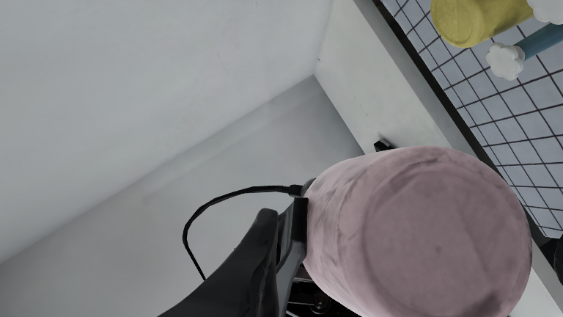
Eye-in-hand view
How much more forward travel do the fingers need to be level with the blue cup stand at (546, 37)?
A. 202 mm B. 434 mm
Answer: A
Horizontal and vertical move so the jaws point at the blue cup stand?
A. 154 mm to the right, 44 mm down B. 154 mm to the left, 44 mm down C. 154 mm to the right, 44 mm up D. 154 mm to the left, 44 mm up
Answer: C
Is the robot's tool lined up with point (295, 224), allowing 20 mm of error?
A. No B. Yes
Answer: A
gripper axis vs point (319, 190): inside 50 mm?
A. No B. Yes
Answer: B
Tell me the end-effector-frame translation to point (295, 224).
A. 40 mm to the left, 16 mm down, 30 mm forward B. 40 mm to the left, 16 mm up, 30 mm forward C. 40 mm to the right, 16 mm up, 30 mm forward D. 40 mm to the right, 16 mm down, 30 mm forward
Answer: A
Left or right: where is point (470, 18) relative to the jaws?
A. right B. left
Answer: A
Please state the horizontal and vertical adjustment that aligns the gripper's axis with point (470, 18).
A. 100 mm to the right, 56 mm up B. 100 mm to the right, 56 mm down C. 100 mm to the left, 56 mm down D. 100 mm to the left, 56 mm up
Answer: A
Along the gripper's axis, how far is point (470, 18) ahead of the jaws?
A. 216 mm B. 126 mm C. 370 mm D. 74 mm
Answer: A
